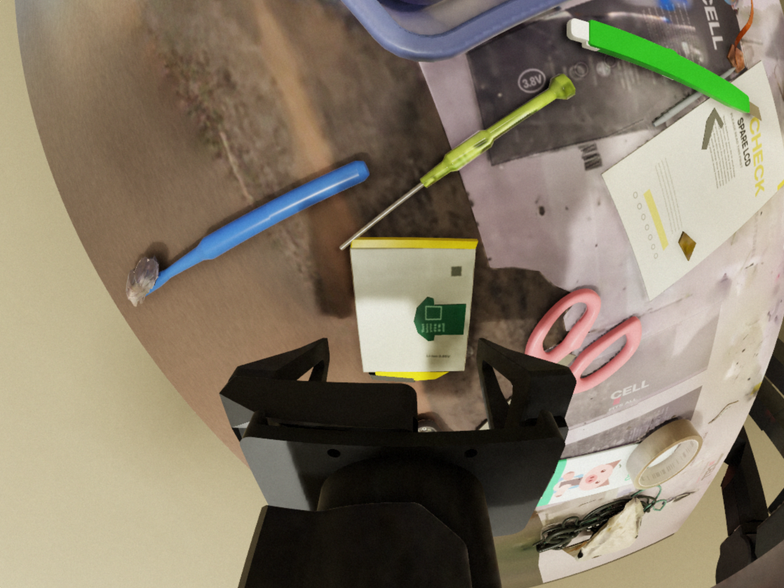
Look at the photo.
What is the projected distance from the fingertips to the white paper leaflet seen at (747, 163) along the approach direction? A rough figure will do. 1 centimetre
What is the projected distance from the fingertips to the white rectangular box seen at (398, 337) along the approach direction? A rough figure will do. 2 centimetres
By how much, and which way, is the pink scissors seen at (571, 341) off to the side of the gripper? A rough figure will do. 12 centimetres to the right
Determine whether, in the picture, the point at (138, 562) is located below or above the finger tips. Below
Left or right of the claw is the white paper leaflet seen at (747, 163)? Right
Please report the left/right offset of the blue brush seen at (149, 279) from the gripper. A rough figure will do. 17 centimetres to the left
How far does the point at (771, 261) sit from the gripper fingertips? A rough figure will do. 34 centimetres
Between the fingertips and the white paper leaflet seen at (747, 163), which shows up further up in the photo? The white paper leaflet seen at (747, 163)
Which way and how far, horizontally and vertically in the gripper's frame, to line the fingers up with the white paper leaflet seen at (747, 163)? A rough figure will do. 26 centimetres to the right / 14 centimetres up
